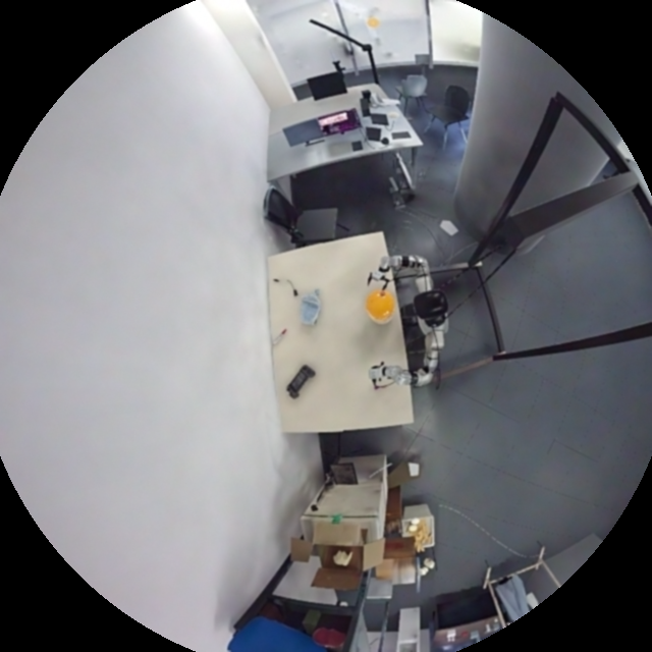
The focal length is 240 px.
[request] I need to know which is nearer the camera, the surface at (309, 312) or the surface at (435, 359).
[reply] The surface at (435, 359) is nearer the lens.
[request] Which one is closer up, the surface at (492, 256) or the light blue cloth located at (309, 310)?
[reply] Closer: the light blue cloth located at (309, 310)
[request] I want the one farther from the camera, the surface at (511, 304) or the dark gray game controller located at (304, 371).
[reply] My answer is the surface at (511, 304).
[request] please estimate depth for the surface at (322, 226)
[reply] It's 1.99 m away.
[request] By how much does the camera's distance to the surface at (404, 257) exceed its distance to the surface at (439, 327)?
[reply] Around 0.22 m deeper.
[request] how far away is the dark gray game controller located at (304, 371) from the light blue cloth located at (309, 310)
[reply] That's roughly 0.38 m.
